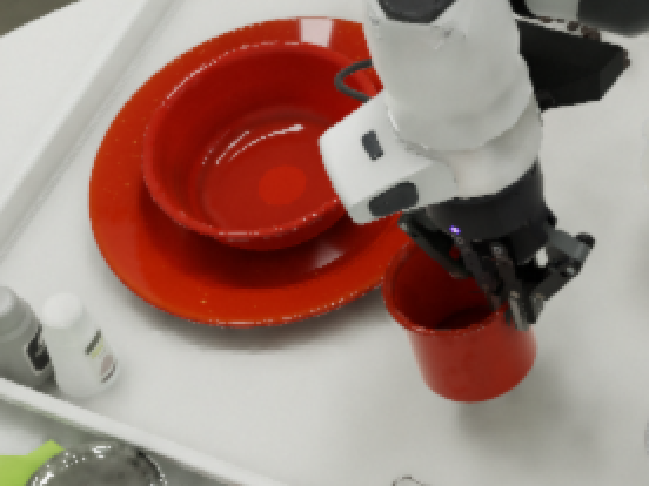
Estimate depth: the spot at pixel <83, 165>. [meters] It's about 3.81 meters away.
How far does the spot at pixel <83, 165> sit from the spot at pixel <480, 285>? [meters] Somewhere around 0.42 meters.
Would you say the spot at pixel <372, 456> sits under 7.2 meters away from the camera? yep
Camera distance of the spot at pixel <48, 85>? [meters] It's 3.86 meters away.
Distance of the spot at pixel <313, 12> relative to the spot at pixel <48, 85>? [meters] It's about 0.19 meters.
Is the spot at pixel <313, 12> nearer than 2.3 meters to the camera or not? nope
Distance of the spot at pixel <546, 38> from the lens? [meters] Looks like 3.42 meters.
